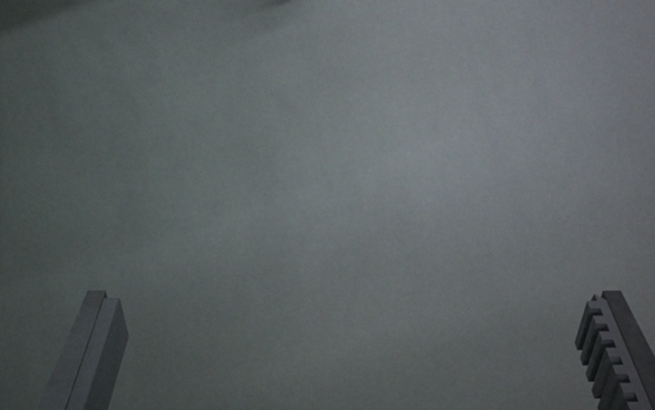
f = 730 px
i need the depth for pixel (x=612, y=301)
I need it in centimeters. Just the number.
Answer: 14.3
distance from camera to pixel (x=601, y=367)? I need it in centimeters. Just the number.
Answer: 13.6
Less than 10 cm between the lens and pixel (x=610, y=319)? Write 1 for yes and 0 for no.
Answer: 0
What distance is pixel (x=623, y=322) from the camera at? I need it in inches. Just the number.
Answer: 5.4
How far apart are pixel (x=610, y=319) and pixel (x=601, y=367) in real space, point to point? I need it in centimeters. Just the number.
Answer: 1.0
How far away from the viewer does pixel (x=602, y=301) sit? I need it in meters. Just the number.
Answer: 0.143
